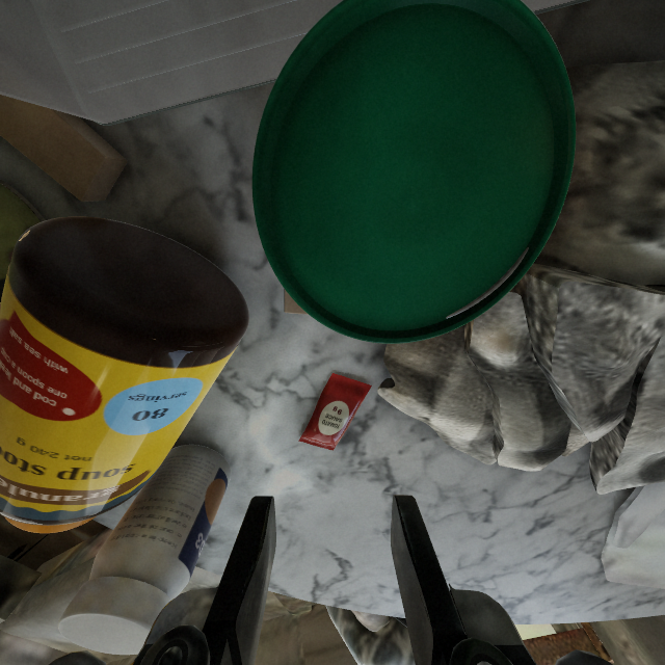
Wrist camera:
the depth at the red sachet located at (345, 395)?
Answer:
18.5 centimetres
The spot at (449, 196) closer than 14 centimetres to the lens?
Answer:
Yes
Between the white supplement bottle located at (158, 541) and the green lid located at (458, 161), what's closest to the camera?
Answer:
The green lid
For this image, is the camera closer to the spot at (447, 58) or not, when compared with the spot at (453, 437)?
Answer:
Yes
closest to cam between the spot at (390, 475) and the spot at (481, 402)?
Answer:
The spot at (481, 402)
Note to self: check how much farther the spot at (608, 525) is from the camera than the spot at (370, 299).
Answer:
15.5 centimetres
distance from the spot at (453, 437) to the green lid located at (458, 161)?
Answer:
17.1 centimetres
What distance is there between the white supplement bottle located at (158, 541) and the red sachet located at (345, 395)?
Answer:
12.9 centimetres
